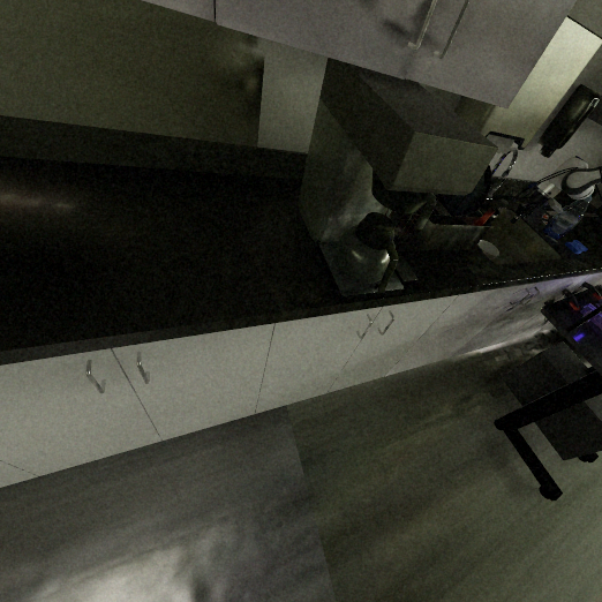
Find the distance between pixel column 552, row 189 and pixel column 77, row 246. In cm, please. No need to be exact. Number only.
170

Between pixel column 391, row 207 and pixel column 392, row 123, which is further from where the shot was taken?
pixel column 391, row 207

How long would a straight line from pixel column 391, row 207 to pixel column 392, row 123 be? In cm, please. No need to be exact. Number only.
18

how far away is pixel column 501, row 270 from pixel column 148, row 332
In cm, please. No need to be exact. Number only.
116

